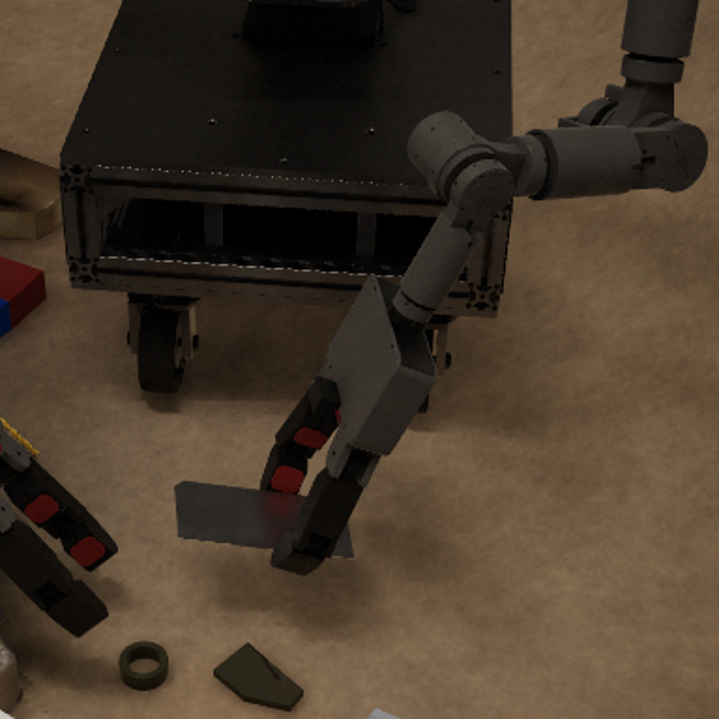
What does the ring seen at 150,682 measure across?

~0.05 m

